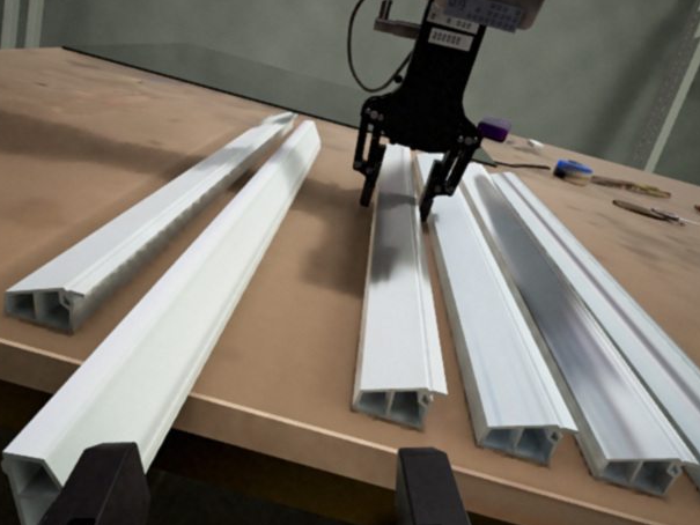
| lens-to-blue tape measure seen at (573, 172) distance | 80 centimetres |
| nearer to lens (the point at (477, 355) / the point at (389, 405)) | the point at (389, 405) |
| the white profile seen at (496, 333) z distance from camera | 25 centimetres |
